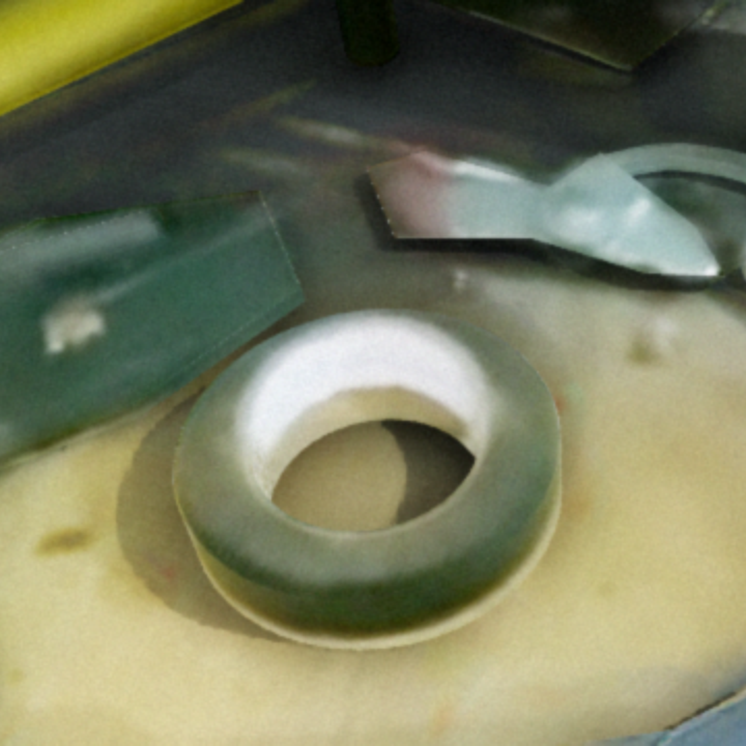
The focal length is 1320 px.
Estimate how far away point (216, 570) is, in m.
0.22
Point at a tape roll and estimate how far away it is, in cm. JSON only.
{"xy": [359, 351], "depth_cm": 24.5}
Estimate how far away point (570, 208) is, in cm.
28.1
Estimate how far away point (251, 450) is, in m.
0.23
